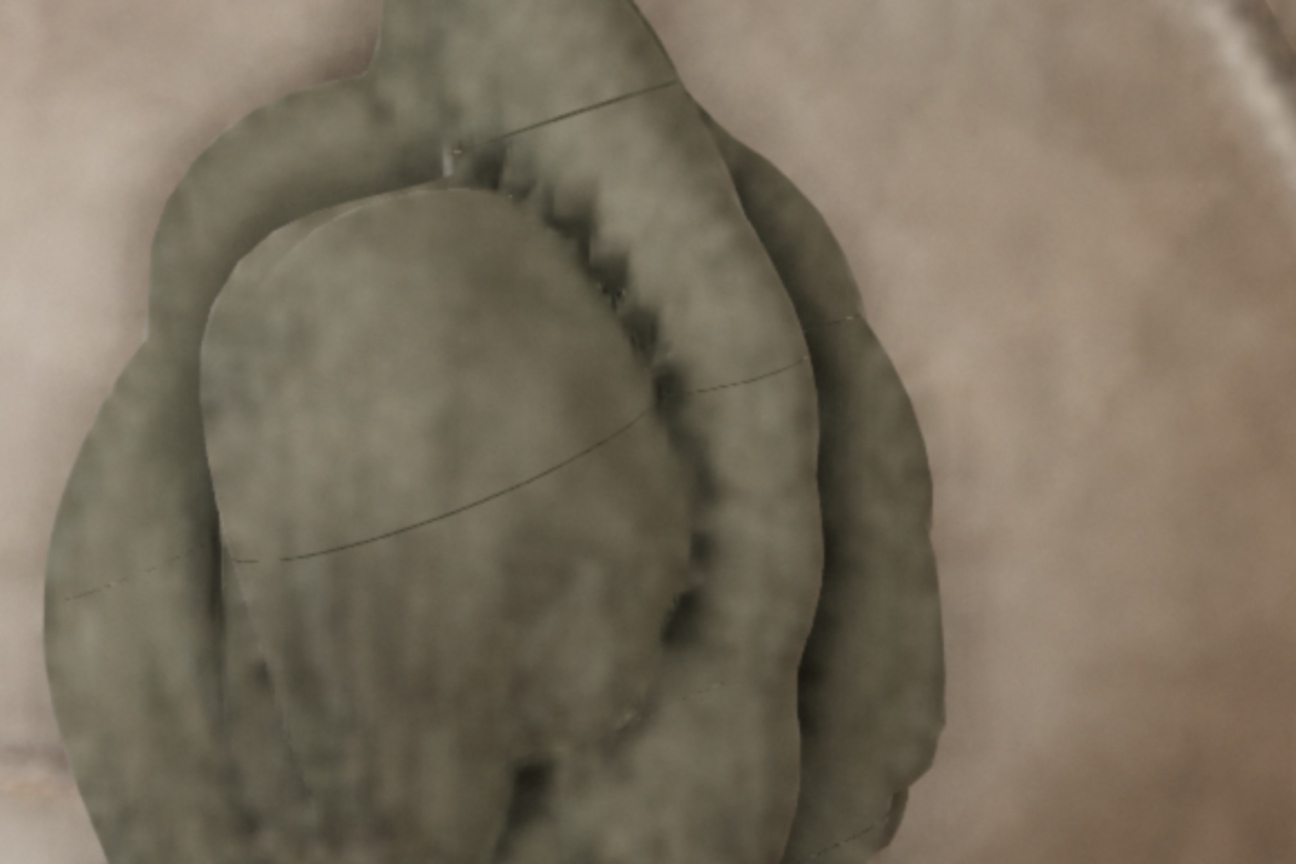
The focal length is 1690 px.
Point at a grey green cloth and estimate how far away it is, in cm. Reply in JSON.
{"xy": [399, 468], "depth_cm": 11.8}
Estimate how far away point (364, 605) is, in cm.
12.2
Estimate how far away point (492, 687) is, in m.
0.131
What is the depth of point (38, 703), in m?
0.178
